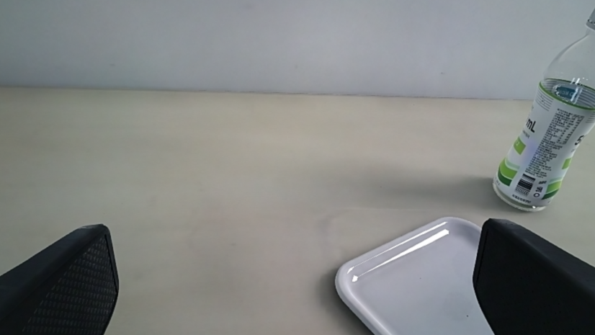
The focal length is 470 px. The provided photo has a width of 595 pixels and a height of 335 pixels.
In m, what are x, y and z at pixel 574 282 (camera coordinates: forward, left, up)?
(0.089, -0.052, -0.022)

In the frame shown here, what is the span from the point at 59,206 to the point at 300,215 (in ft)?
0.76

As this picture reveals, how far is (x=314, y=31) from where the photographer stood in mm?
680

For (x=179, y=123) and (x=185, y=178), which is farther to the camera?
(x=179, y=123)

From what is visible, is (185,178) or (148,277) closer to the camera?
(148,277)

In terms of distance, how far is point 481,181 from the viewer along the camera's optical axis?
1.977 ft

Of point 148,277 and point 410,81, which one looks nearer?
point 148,277

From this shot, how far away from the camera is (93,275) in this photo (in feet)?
0.37

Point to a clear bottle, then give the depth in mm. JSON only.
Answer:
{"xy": [547, 161], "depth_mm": 525}

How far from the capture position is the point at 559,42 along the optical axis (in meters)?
0.80

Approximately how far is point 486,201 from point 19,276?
55.0 centimetres

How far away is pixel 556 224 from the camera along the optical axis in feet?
1.80

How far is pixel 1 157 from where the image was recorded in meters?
0.49

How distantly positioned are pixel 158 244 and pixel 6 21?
363 mm

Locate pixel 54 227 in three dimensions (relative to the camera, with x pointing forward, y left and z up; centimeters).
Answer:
(41.9, 21.7, -5.3)

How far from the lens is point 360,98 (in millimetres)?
752

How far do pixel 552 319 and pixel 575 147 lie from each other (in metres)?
0.50

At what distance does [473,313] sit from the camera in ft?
1.34
